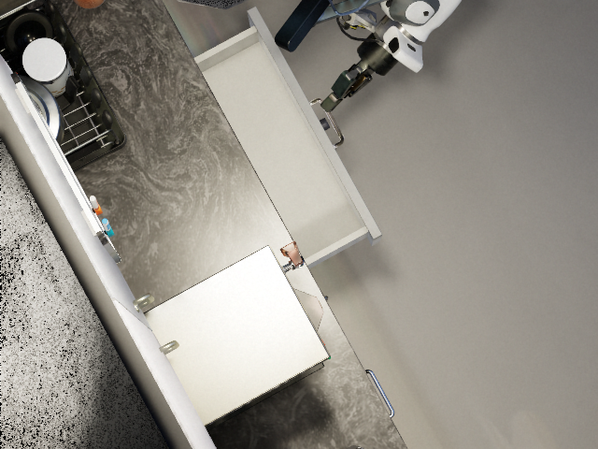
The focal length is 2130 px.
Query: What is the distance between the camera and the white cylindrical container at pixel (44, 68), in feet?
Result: 12.1
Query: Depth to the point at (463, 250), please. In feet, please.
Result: 15.6
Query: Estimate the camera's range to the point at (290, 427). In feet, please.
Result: 12.7
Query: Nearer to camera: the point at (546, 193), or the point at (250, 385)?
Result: point at (250, 385)
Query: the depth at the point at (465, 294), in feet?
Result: 15.6
